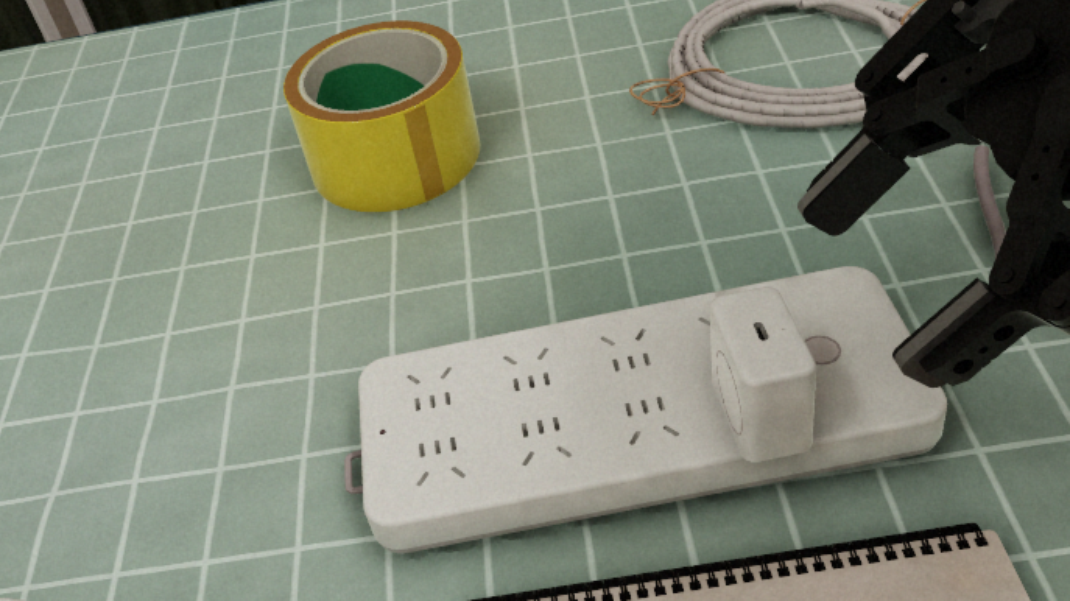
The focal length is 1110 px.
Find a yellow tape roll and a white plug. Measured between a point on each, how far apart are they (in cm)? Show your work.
Yellow tape roll: at (352, 91), depth ~ 65.0 cm
White plug: at (762, 394), depth ~ 38.6 cm
Offset across the image ~ 22.5 cm
Depth offset = 65.0 - 38.6 = 26.4 cm
Distance = sqrt(offset across the image**2 + depth offset**2) = sqrt(22.5**2 + 26.4**2) = 34.7 cm
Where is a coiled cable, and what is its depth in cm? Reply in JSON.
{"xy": [740, 100], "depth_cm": 60.7}
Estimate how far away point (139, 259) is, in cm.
61.3
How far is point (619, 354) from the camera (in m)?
0.464
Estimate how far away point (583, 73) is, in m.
0.675
